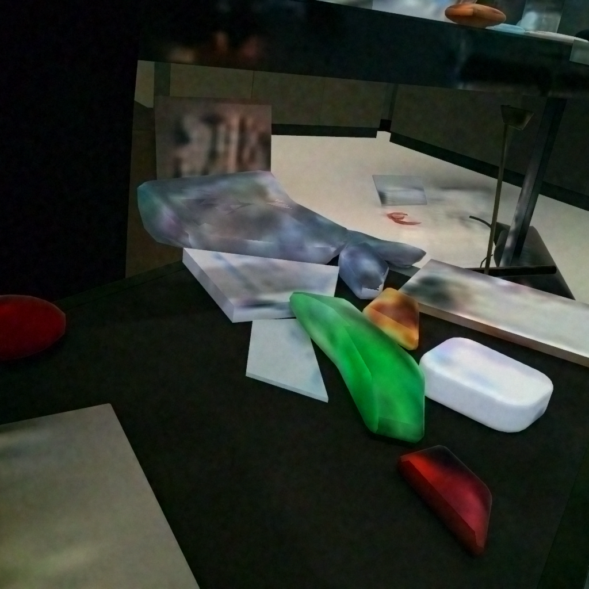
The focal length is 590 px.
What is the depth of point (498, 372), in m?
0.24
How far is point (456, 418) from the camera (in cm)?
23.9
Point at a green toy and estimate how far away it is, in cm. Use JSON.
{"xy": [394, 398], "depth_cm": 21.3}
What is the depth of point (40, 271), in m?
0.35
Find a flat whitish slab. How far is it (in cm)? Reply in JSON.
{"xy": [535, 313], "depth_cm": 32.8}
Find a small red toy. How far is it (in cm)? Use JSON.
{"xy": [469, 495], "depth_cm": 18.1}
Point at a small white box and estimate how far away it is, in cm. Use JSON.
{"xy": [466, 364], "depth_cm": 24.8}
